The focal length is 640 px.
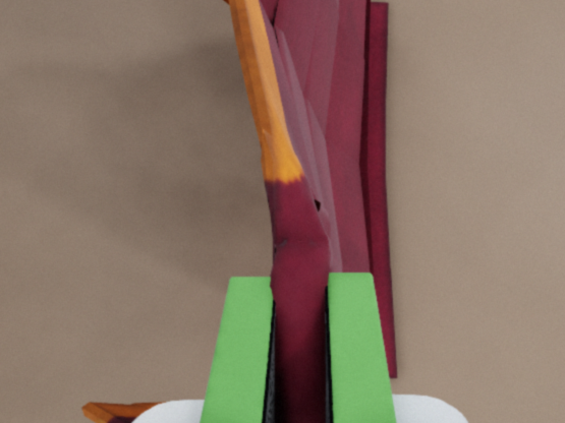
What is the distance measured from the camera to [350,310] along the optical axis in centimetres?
10.5

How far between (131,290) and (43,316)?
64 millimetres

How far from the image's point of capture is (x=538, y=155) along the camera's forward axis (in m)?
0.481

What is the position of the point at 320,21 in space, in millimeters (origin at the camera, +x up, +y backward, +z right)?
(90, -303, 18)

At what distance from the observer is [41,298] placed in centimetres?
46.3

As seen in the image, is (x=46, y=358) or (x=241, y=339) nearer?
(x=241, y=339)

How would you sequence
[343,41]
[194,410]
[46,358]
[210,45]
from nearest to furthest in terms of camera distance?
1. [194,410]
2. [343,41]
3. [46,358]
4. [210,45]

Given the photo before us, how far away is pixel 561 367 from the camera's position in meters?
0.456

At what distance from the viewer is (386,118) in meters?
0.485

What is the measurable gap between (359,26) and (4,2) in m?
0.275

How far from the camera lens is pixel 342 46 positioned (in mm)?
383

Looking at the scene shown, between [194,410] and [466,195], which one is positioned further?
[466,195]

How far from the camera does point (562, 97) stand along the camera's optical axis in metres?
0.489

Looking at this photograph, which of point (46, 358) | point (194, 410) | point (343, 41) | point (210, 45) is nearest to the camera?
point (194, 410)

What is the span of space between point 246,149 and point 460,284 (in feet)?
0.614

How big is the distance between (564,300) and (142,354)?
1.016 feet

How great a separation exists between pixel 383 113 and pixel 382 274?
121mm

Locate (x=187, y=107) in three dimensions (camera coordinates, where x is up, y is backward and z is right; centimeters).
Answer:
(7.8, -48.6, -7.1)

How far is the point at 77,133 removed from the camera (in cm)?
48.2

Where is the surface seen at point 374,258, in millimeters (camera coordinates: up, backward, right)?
(-34, -463, 67)

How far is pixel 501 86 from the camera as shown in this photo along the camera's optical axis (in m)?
0.490

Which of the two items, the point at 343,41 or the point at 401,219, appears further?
the point at 401,219

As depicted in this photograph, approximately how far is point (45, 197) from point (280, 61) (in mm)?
317
